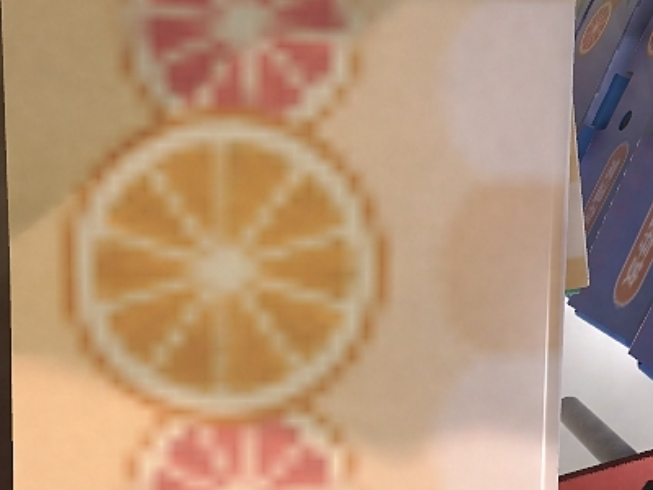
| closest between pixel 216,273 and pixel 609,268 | pixel 216,273 |
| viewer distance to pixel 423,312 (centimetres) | 10.3 |
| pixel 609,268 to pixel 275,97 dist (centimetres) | 33.9 |
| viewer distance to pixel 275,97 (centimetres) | 9.8 |
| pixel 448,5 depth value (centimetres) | 9.9 |
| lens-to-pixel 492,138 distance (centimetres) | 10.1 |
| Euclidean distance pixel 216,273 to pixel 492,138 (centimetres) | 3.6 |
